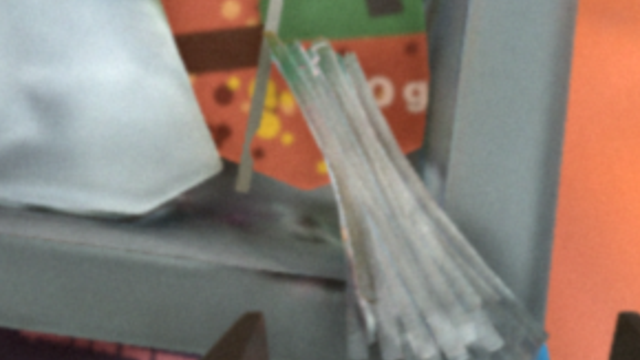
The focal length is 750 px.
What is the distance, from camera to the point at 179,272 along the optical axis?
159mm

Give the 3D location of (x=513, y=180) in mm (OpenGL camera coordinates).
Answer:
(40, 0, -153)

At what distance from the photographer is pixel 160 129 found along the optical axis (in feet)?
0.668

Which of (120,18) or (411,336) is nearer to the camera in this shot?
(411,336)

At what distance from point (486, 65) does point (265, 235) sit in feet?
0.272

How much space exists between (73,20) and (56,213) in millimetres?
51

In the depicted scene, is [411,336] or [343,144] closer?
[411,336]

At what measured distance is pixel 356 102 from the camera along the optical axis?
0.172 m

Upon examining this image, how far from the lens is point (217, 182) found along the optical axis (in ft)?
0.778

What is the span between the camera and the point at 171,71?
0.210 metres

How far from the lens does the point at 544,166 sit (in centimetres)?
15.2

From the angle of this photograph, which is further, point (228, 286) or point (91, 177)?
point (91, 177)

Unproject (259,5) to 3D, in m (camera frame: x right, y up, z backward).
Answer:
(-0.018, 0.051, -0.220)

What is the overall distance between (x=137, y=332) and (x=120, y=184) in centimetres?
5.1

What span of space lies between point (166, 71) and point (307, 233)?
0.059 m

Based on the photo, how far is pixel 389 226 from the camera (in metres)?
0.147

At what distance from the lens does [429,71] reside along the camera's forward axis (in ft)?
0.659
